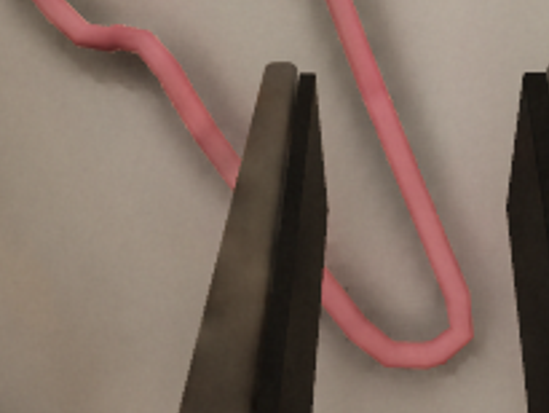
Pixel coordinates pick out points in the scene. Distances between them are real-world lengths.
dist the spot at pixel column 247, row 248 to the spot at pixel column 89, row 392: 3.8 in
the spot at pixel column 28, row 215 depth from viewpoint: 7.2 in
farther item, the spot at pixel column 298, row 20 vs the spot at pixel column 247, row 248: the spot at pixel column 298, row 20
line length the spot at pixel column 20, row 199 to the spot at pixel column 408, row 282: 3.1 in
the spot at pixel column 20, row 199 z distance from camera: 7.2 in
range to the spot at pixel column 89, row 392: 7.1 in
